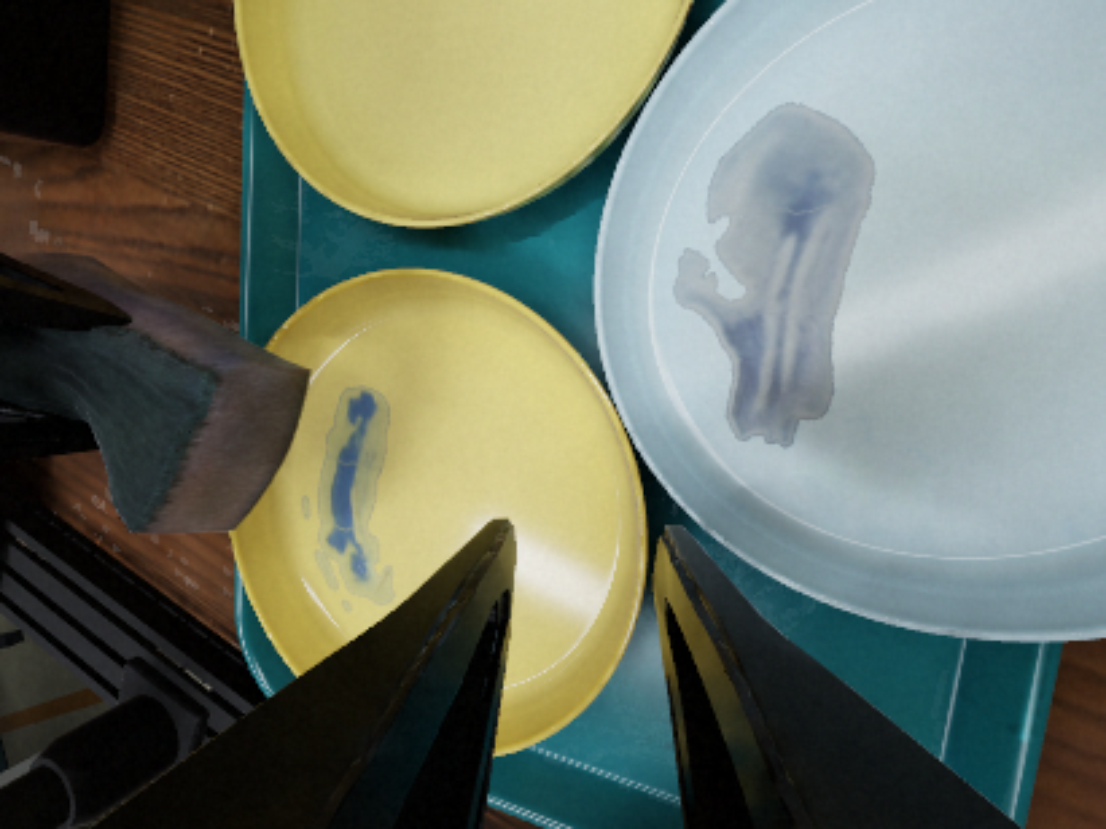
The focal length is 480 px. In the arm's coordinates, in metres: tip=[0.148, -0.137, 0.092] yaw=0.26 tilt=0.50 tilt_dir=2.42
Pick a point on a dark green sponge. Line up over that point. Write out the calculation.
Dark green sponge: pixel (184, 437)
Going straight down, the gripper lands at: (658, 467)
Gap right in the picture ~ -0.099 m
Gap up in the picture ~ 0.017 m
Picture right, in the arm's axes = (cos(yaw), sin(yaw)) = (cos(0.26), sin(0.26)) = (0.966, 0.257)
Picture up, in the arm's axes = (-sin(yaw), cos(yaw)) = (-0.257, 0.966)
Move = gap right * picture right + gap up * picture up = -0.099 * (0.966, 0.257) + 0.017 * (-0.257, 0.966) = (-0.100, -0.009) m
New position = tip + move = (0.148, -0.137) + (-0.100, -0.009) = (0.048, -0.146) m
Distance to move = sqrt((-0.100)**2 + (-0.009)**2) = 0.100 m
Lined up before the move (within 0.02 m)? 0.100 >= 0.02, so no
